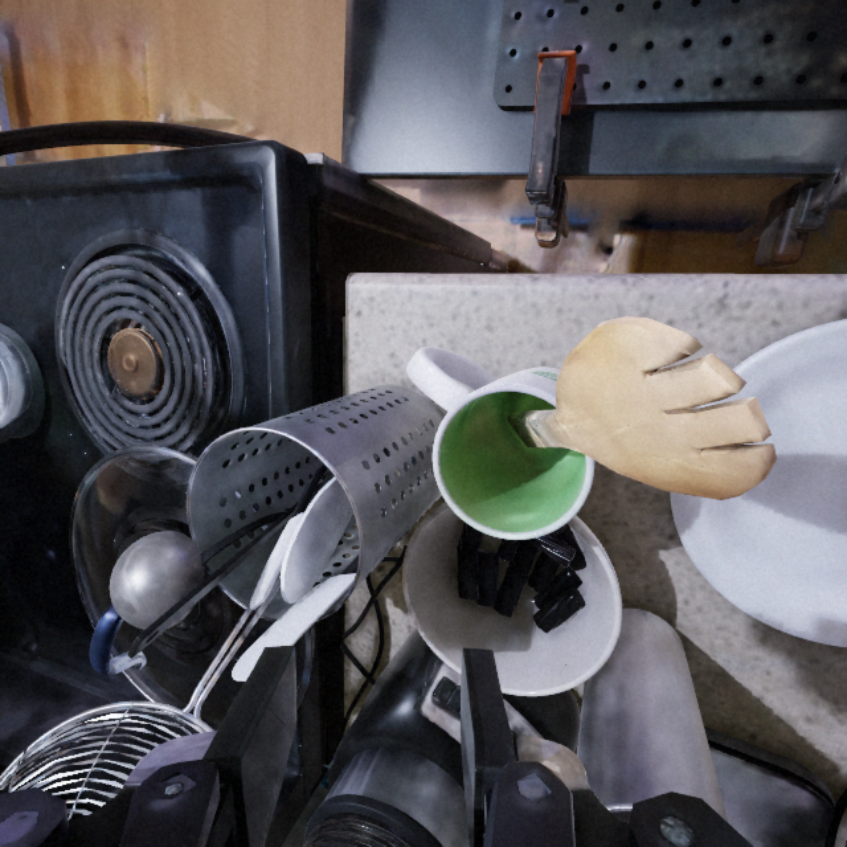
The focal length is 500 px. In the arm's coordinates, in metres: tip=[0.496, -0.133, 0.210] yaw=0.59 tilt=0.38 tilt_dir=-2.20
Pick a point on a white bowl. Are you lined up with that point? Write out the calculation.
White bowl: pixel (461, 624)
Spot straight below the gripper: (532, 441)
Offset right in the image ≈ -0.052 m
Offset up in the image ≈ -0.164 m
Image right, in the arm's axes = (cos(yaw), sin(yaw)) = (cos(0.59), sin(0.59)) = (0.831, 0.556)
Image up, in the arm's axes = (-sin(yaw), cos(yaw)) = (-0.556, 0.831)
Move = offset right · image right + offset up · image up = -0.052 · (0.831, 0.556) + (-0.164) · (-0.556, 0.831) = (0.048, -0.165) m
Goal = tip + move = (0.496, -0.133) + (0.048, -0.165) = (0.544, -0.298) m
Distance to move = √(0.048² + (-0.165)²) = 0.172 m
Lined up (within 0.02 m)? 0.172 ≥ 0.02, so no
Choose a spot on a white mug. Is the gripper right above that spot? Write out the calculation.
White mug: pixel (523, 478)
Spot straight below the gripper: (532, 441)
Offset right in the image ≈ -0.004 m
Offset up in the image ≈ -0.026 m
Image right, in the arm's axes = (cos(yaw), sin(yaw)) = (cos(0.59), sin(0.59)) = (0.831, 0.556)
Image up, in the arm's axes = (-sin(yaw), cos(yaw)) = (-0.556, 0.831)
Move = offset right · image right + offset up · image up = -0.004 · (0.831, 0.556) + (-0.026) · (-0.556, 0.831) = (0.011, -0.024) m
Goal = tip + move = (0.496, -0.133) + (0.011, -0.024) = (0.507, -0.157) m
Distance to move = √(0.011² + (-0.024)²) = 0.026 m
Lined up (within 0.02 m)? 0.026 ≥ 0.02, so no
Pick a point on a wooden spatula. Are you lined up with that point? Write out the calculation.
Wooden spatula: pixel (641, 442)
Spot straight below the gripper: (532, 441)
Offset right in the image ≈ 0.057 m
Offset up in the image ≈ 0.045 m
Image right, in the arm's axes = (cos(yaw), sin(yaw)) = (cos(0.59), sin(0.59)) = (0.831, 0.556)
Image up, in the arm's axes = (-sin(yaw), cos(yaw)) = (-0.556, 0.831)
Move = offset right · image right + offset up · image up = 0.057 · (0.831, 0.556) + 0.045 · (-0.556, 0.831) = (0.022, 0.069) m
Goal = tip + move = (0.496, -0.133) + (0.022, 0.069) = (0.518, -0.064) m
Distance to move = √(0.022² + 0.069²) = 0.072 m
Lined up (within 0.02 m)? 0.072 ≥ 0.02, so no
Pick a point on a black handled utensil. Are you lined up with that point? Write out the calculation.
Black handled utensil: pixel (279, 522)
Spot straight below the gripper: (532, 441)
Offset right in the image ≈ -0.154 m
Offset up in the image ≈ -0.052 m
Image right, in the arm's axes = (cos(yaw), sin(yaw)) = (cos(0.59), sin(0.59)) = (0.831, 0.556)
Image up, in the arm's axes = (-sin(yaw), cos(yaw)) = (-0.556, 0.831)
Move = offset right · image right + offset up · image up = -0.154 · (0.831, 0.556) + (-0.052) · (-0.556, 0.831) = (-0.099, -0.129) m
Goal = tip + move = (0.496, -0.133) + (-0.099, -0.129) = (0.397, -0.262) m
Distance to move = √((-0.099)² + (-0.129)²) = 0.163 m
Lined up (within 0.02 m)? 0.163 ≥ 0.02, so no
